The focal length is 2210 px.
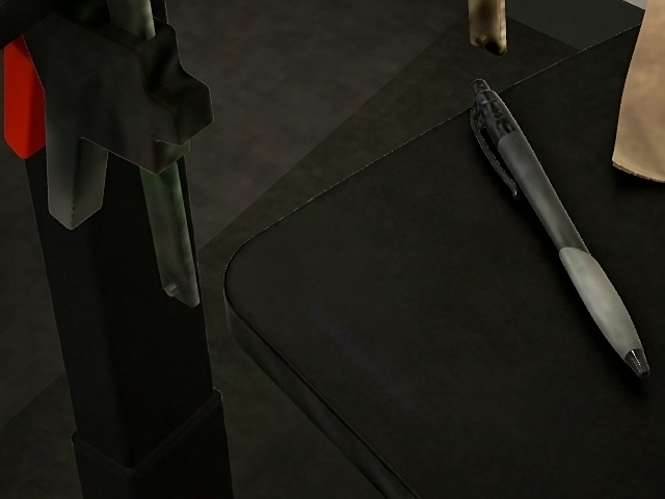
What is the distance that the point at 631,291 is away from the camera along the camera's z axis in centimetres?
71.7

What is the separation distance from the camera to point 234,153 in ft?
7.161

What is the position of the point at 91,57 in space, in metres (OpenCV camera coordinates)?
(-0.093, -0.074, 0.858)

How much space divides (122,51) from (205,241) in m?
1.264

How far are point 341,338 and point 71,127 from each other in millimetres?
238

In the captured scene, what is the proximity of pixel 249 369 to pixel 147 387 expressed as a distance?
2.505 feet

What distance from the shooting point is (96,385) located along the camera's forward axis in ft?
3.984

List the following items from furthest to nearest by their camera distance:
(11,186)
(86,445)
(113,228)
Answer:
(11,186) → (86,445) → (113,228)

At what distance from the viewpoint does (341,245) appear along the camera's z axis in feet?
2.419

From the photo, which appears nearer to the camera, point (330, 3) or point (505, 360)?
point (505, 360)

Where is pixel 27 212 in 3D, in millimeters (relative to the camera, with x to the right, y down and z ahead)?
(-295, -36, 2140)

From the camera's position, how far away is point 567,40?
7.430ft

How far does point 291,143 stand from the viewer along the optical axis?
2.188 m

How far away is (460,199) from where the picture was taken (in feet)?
2.462

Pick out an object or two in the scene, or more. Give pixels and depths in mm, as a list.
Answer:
- pen (508,134): 756 mm

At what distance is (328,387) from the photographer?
69.4 cm

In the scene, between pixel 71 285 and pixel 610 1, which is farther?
pixel 610 1

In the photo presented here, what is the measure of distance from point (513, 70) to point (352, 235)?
1.526m
